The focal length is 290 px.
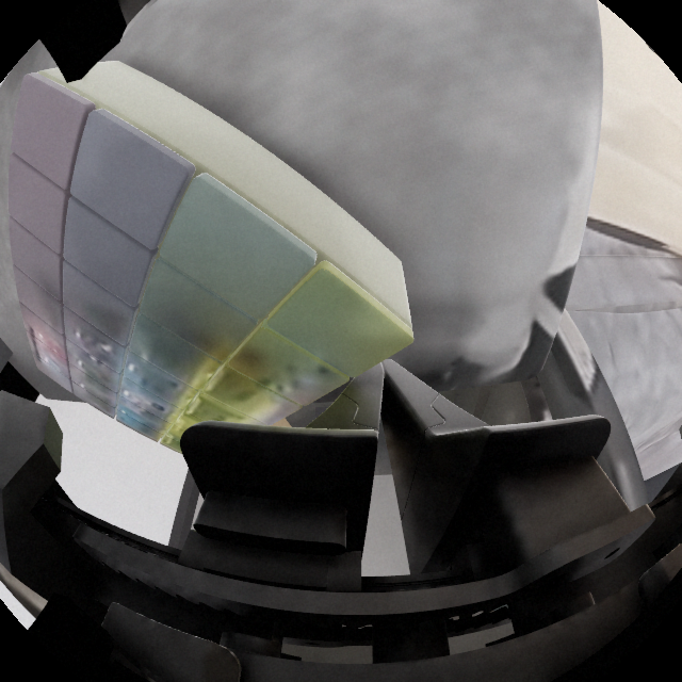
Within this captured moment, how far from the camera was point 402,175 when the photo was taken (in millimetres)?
83

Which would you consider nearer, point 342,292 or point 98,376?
point 342,292

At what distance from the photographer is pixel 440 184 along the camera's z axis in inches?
3.31

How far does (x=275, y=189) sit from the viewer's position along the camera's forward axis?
6.2 cm

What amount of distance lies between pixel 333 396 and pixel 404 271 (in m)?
0.093

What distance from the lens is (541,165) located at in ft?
0.235

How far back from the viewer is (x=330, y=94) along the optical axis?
6.4cm

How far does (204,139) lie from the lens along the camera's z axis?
52 mm

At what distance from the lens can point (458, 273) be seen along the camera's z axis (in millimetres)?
109

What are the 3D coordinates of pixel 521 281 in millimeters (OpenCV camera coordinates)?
(78, -25, 108)

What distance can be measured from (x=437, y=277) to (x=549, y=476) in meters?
0.090

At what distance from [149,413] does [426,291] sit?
14.2 cm

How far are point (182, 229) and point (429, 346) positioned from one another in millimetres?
119

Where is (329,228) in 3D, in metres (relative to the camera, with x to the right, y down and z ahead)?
(-0.003, -0.028, 0.071)

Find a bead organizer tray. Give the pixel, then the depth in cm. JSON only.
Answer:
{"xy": [168, 297], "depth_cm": 6.7}

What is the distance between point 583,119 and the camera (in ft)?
0.178

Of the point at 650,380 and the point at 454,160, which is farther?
the point at 650,380

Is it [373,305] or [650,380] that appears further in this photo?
[650,380]
